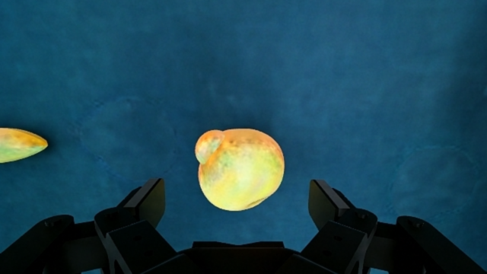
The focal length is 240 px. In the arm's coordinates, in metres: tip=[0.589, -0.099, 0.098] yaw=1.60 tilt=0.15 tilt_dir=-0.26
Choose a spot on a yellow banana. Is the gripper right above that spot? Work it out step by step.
Yellow banana: at (17, 144)
Spot straight below the gripper: (239, 165)
Gap right in the picture ≈ -0.203 m
Gap up in the picture ≈ -0.005 m (as if seen from straight overhead; perspective puts the point's pixel above the landing spot)
Picture right, in the arm's axes = (cos(yaw), sin(yaw)) = (cos(1.60), sin(1.60)) = (-0.029, 1.000)
Picture up, in the arm's axes = (-sin(yaw), cos(yaw)) = (-1.000, -0.029)
Move = gap right · picture right + gap up · picture up = -0.203 · (-0.029, 1.000) + (-0.005) · (-1.000, -0.029) = (0.011, -0.203) m
Goal = tip + move = (0.589, -0.099) + (0.011, -0.203) = (0.600, -0.302) m
Length of the move = √(0.011² + (-0.203)²) = 0.203 m
Lined up (within 0.02 m)? 0.203 ≥ 0.02, so no
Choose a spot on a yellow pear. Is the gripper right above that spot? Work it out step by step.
Yellow pear: at (225, 154)
Spot straight below the gripper: (239, 165)
Gap right in the picture ≈ -0.011 m
Gap up in the picture ≈ 0.006 m
Picture right, in the arm's axes = (cos(yaw), sin(yaw)) = (cos(1.60), sin(1.60)) = (-0.029, 1.000)
Picture up, in the arm's axes = (-sin(yaw), cos(yaw)) = (-1.000, -0.029)
Move = gap right · picture right + gap up · picture up = -0.011 · (-0.029, 1.000) + 0.006 · (-1.000, -0.029) = (-0.006, -0.011) m
Goal = tip + move = (0.589, -0.099) + (-0.006, -0.011) = (0.583, -0.110) m
Length of the move = √((-0.006)² + (-0.011)²) = 0.013 m
Lined up (within 0.02 m)? 0.013 < 0.02, so yes
